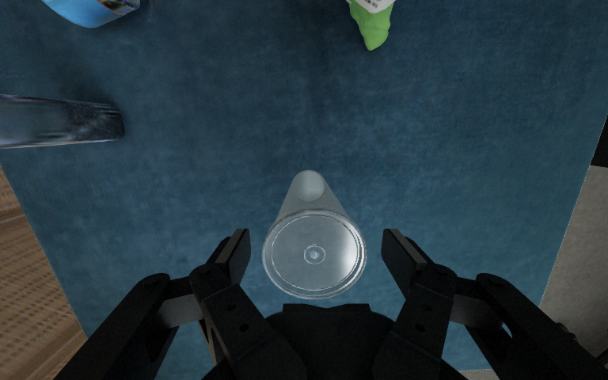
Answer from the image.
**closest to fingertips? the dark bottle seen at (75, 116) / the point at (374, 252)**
The point at (374, 252).

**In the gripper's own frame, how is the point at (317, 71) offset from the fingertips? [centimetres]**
0.6 cm right, 12.5 cm up, 12.0 cm forward.

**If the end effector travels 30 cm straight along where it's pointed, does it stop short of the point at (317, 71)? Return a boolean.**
False

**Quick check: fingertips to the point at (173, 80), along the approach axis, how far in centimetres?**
~12.0 cm.

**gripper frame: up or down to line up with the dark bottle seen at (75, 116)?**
Up.

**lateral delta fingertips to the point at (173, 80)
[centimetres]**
14.5 cm left.

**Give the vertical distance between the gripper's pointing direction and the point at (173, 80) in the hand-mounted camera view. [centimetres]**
11.6 cm up.

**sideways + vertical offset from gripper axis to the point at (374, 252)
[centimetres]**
8.8 cm right, 9.3 cm down.

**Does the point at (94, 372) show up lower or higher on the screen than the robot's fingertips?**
Lower.

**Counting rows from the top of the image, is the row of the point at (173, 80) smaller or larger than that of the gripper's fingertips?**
Smaller.

